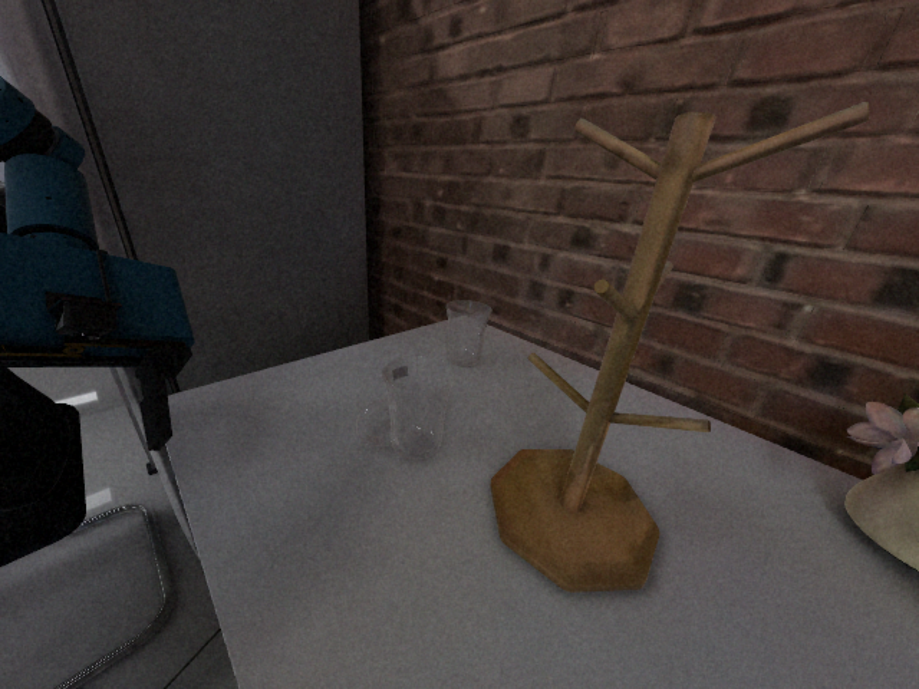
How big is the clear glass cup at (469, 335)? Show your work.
Actual size ≈ 12.3 cm
Endpoints: (469, 300), (469, 366)
Apparent size = 366 - 300 = 66 px
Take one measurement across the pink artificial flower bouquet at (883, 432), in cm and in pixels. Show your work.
Actual size ≈ 6.4 cm
Endpoints: (883, 403), (883, 472)
Apparent size = 472 - 403 = 69 px
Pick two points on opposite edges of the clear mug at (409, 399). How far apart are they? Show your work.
Actual size ≈ 11.3 cm
Endpoints: (393, 448), (424, 356)
Apparent size = √((424 - 393)² + (448 - 356)²) = 97 px
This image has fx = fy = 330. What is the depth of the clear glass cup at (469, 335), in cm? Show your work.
Distance = focal length · actual size / apparent size = 330 · 12.3 / 66 = 61.5 cm
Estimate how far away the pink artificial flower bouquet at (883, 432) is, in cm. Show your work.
Distance = focal length · actual size / apparent size = 330 · 6.4 / 69 = 30.6 cm
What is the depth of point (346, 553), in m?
0.285
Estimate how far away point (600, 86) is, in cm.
52.1
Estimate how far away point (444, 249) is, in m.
0.846
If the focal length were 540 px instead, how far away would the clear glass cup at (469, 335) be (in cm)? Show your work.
Distance = focal length · actual size / apparent size = 540 · 12.3 / 66 = 100.6 cm
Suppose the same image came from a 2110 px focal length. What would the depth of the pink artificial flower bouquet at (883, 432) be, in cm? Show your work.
Distance = focal length · actual size / apparent size = 2110 · 6.4 / 69 = 195.7 cm
